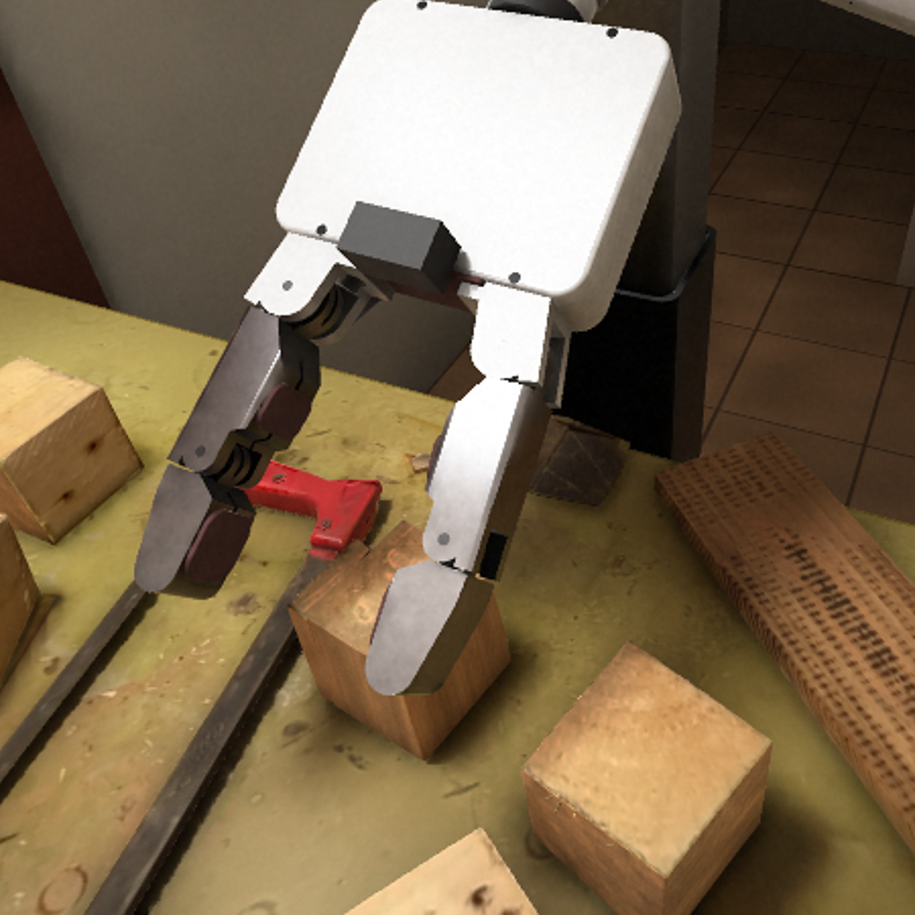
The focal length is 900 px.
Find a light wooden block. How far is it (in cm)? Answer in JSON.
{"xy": [690, 798], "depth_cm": 36.3}
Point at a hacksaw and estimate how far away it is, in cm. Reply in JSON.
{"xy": [348, 515], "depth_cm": 56.1}
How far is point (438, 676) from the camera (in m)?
0.35
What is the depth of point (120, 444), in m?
0.61
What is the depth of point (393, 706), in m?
0.44
